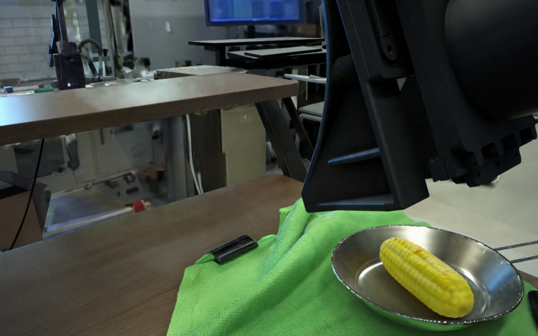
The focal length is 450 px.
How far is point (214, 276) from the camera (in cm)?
37.8
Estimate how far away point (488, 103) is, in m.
0.173
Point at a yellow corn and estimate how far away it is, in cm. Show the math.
Pixel: (421, 275)
Edges: (413, 294), (439, 259)
Apparent size = √((439 - 413)² + (294 - 259)²) = 44 px
Real size ≈ 3.3 cm
Distance = focal length · real size / apparent size = 450 · 3.3 / 44 = 33.8 cm
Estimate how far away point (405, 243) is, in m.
0.356
